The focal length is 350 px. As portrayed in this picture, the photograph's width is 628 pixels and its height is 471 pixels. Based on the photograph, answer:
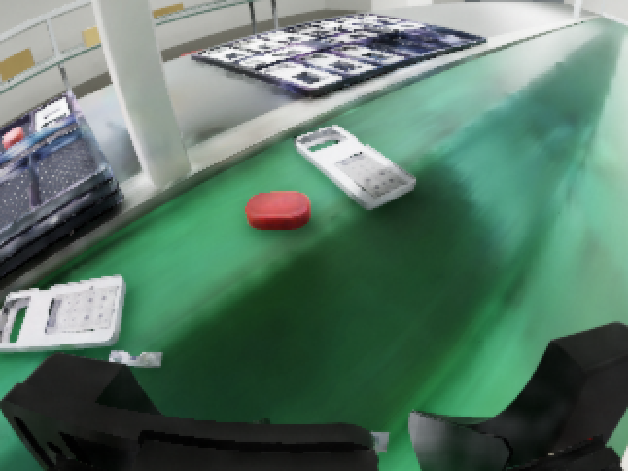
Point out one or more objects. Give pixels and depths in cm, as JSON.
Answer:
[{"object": "white rectangular casing", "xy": [59, 341], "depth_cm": 20.2}]

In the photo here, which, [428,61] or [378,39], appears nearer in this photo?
[428,61]

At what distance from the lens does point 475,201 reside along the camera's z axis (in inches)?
11.63

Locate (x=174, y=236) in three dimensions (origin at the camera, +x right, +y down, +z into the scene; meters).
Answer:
(-0.123, 0.002, 0.290)

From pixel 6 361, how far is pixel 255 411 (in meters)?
0.220

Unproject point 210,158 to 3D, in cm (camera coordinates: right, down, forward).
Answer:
(-10.9, -8.0, 35.0)

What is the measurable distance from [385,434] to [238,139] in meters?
0.326

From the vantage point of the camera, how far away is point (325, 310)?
0.229 metres

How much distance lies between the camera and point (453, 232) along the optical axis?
27.0 centimetres

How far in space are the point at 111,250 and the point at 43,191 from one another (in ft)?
0.362

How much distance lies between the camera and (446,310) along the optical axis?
0.219m

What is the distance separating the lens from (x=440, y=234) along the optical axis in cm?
27.0

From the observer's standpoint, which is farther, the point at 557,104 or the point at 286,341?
the point at 557,104

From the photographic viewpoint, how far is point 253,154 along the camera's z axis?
1.222 ft

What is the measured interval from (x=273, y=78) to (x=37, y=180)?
0.345 m

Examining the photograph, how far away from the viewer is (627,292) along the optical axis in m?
0.201

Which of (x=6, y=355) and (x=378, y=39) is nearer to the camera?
(x=6, y=355)

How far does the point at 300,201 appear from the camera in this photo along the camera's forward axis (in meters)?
0.288
